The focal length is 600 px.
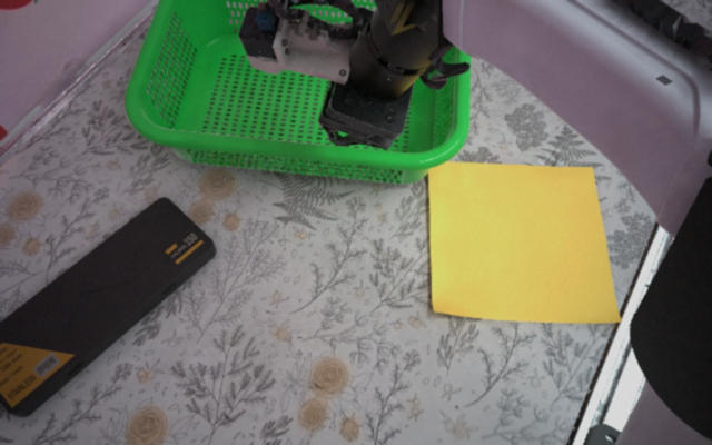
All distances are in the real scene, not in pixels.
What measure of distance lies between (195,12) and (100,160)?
22.3 centimetres

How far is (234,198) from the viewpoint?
27.59 inches

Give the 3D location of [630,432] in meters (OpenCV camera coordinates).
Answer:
(0.161, 0.123, 0.351)

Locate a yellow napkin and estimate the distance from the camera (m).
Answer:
[525,265], 0.665 m

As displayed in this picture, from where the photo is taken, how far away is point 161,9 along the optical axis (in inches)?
27.64

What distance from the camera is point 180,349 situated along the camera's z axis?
0.616 meters

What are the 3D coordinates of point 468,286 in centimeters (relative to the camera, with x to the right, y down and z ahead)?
(12.4, 7.0, 65.2)

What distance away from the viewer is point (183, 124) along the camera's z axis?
2.432 feet

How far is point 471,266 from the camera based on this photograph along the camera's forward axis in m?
0.663

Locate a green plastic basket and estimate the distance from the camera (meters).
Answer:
[442, 114], 0.706 meters

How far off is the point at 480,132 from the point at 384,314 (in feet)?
0.889

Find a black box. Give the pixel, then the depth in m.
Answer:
(108,274), 0.629 m

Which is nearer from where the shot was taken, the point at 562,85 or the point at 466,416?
the point at 562,85

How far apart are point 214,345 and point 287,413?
0.343ft

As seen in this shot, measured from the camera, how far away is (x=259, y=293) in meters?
0.646

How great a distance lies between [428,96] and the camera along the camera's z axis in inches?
30.33

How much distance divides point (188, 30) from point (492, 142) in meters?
0.410

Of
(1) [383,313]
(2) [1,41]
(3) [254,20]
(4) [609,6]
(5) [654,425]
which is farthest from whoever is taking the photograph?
(2) [1,41]

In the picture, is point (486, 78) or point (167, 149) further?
point (486, 78)

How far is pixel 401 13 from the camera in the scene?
352 mm
